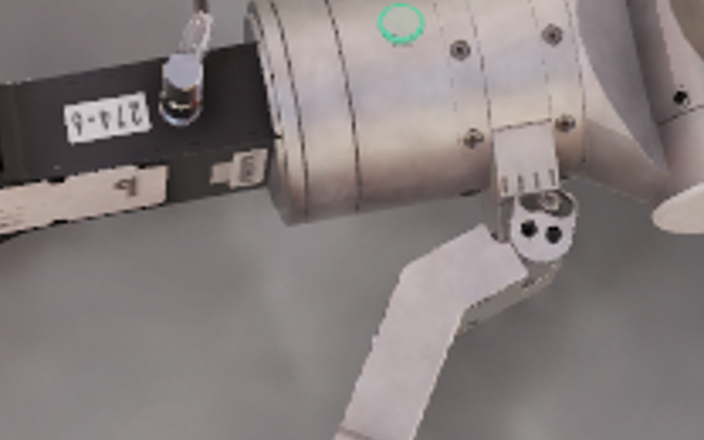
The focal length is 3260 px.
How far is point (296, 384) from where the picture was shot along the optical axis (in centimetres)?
87.4

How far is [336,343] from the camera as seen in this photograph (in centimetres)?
87.8

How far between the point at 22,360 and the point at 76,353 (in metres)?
0.015

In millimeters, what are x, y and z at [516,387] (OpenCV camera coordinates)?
(44, 45, 882)

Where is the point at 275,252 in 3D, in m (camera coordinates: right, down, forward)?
(-0.021, 0.009, 0.883)

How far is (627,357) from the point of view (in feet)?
2.914

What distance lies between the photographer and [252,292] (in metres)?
0.879

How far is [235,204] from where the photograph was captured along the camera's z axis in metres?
0.885

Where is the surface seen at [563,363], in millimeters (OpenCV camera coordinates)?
(57, 39, 885)

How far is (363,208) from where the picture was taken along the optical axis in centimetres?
80.0

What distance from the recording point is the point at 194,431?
866mm

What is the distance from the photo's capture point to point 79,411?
2.833 feet

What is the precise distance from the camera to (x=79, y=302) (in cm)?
87.2

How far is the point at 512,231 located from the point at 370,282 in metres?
0.102
